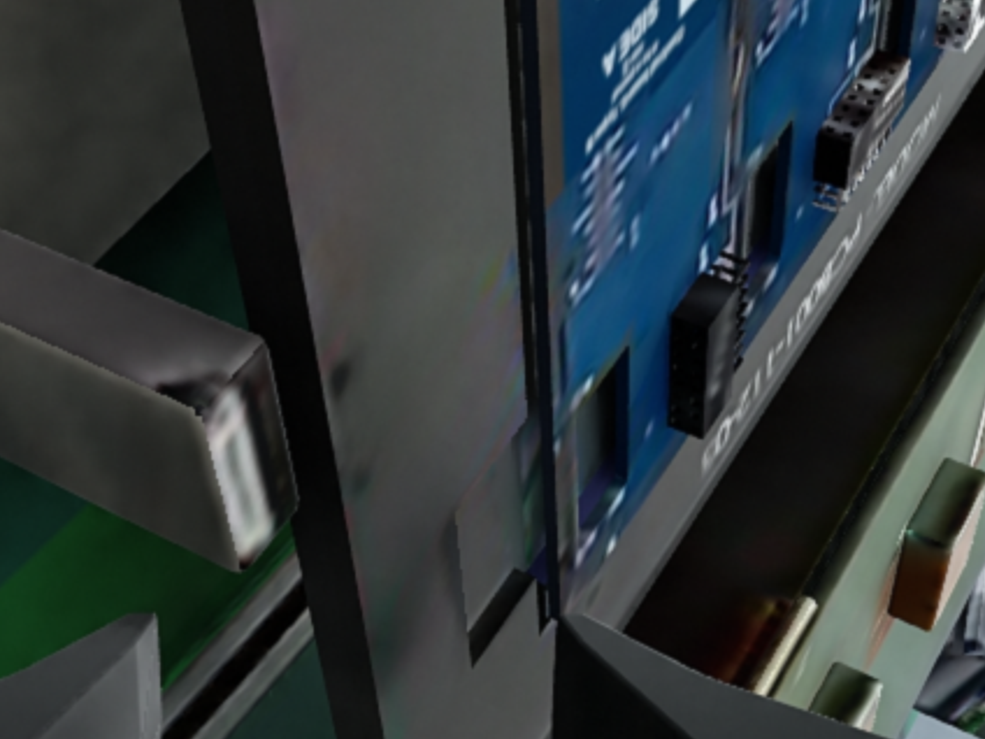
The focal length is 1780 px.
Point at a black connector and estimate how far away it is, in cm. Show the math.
Position in the image: (865, 124)
Edges: (815, 191), (905, 56)
Span in the image = sqrt((905 - 815)**2 + (191 - 56)**2) = 162 px
Physical span ~ 2.3 cm
Depth = focal length * physical span / span in the image = 1780 * 2.3 / 162 = 25.3 cm
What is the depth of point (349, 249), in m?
0.146
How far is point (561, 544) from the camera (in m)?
0.212
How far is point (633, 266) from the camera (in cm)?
19.9
